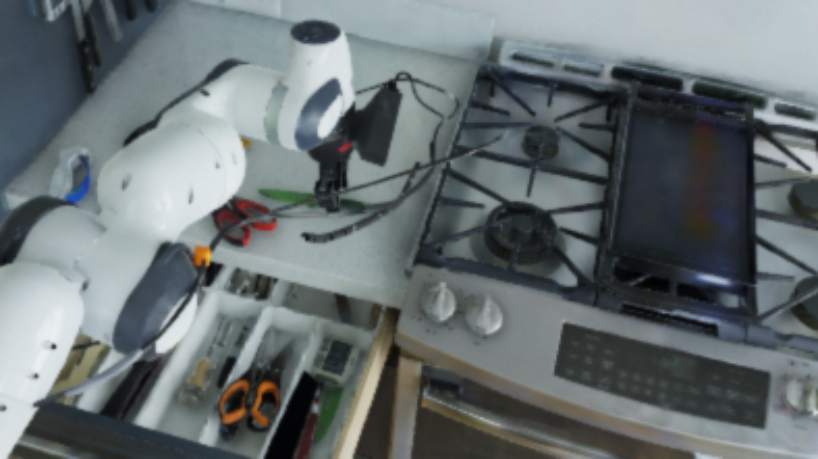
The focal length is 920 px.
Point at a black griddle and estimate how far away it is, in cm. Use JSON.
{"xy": [704, 202], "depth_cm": 148.7}
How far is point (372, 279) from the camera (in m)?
1.41
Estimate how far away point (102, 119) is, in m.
1.65
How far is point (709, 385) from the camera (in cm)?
129.5
